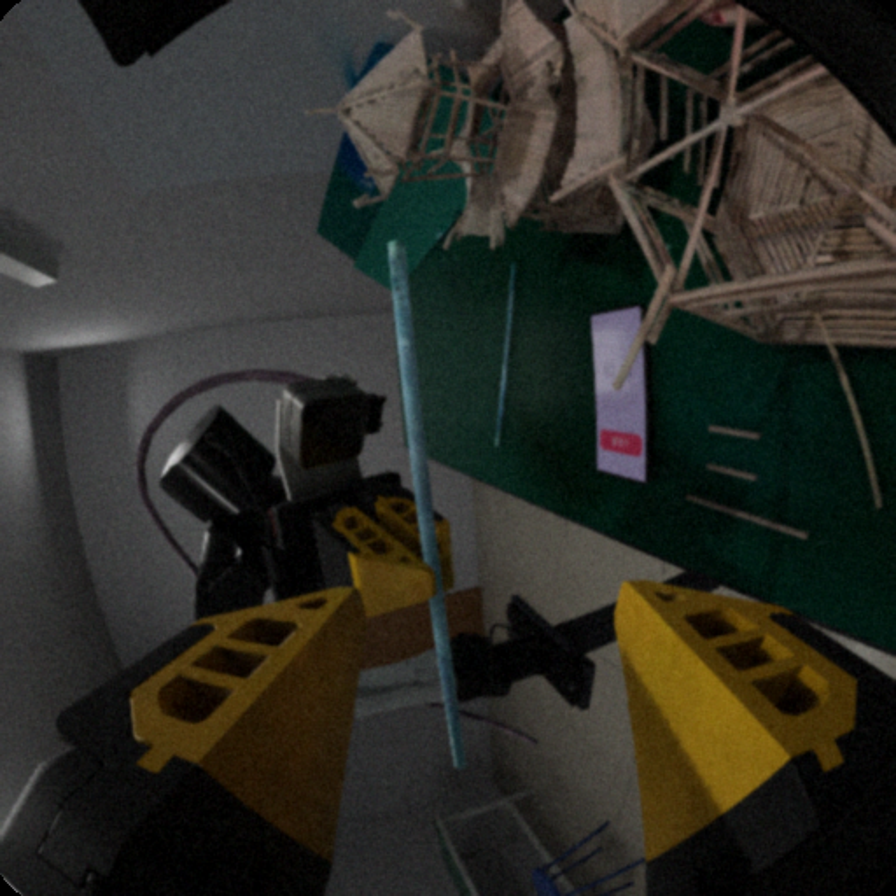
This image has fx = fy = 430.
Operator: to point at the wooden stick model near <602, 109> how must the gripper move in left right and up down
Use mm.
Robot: 71 right, 174 up
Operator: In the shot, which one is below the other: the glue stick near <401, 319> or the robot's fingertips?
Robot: the robot's fingertips
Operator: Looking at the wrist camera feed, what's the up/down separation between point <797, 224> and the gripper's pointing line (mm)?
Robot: 122 up
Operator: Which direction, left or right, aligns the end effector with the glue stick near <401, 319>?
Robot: left
